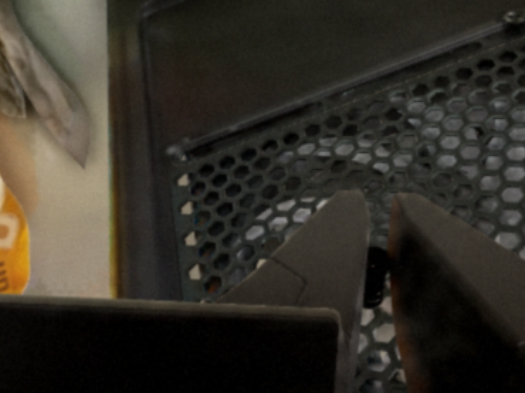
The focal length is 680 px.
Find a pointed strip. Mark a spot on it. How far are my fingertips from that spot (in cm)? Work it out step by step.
Where the fingertips would meet: at (370, 223), depth: about 11.1 cm
Pointed strip: at (58, 98), depth: about 34.5 cm
Forward = object depth - fingertip depth = 34.5 - 11.1 = 23.4 cm
Right of the fingertips: about -13.6 cm
Down from the fingertips: about -4.4 cm
Distance = sqrt(forward^2 + right^2 + down^2) = sqrt(23.4^2 + (-13.6)^2 + (-4.4)^2) = 27.4 cm
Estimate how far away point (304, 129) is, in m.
0.201
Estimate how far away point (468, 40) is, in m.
0.209
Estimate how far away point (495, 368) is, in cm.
6.3
